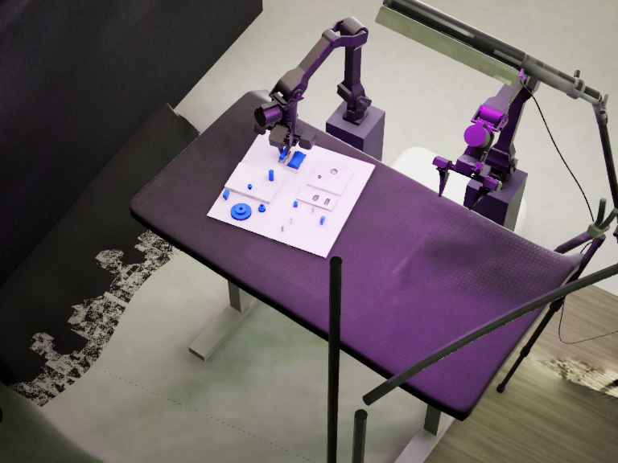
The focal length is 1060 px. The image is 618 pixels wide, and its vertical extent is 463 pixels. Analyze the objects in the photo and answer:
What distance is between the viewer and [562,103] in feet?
14.66

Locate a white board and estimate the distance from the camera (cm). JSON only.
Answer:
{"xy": [338, 183], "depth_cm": 321.3}

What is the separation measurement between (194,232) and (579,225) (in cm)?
167.0

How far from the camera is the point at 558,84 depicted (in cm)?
252.1

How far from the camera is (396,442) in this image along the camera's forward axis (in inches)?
138.71

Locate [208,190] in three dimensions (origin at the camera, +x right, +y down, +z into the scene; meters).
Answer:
(-0.305, -0.125, 3.219)

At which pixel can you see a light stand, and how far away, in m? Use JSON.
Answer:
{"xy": [427, 16], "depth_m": 2.466}

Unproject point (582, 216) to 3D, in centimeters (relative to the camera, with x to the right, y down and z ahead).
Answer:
(105.2, -5.7, 409.9)

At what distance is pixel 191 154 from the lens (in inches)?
130.16

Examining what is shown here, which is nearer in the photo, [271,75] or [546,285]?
[546,285]

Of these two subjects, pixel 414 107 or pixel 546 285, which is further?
pixel 414 107

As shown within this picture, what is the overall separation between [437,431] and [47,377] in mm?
1348

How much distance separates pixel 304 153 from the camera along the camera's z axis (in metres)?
3.30

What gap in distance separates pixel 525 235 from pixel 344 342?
1.39 m

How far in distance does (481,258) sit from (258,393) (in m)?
1.00

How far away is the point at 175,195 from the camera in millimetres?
3207

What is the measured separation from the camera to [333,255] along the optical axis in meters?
3.07

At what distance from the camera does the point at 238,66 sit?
461.1 centimetres

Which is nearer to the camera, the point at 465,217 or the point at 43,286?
the point at 465,217
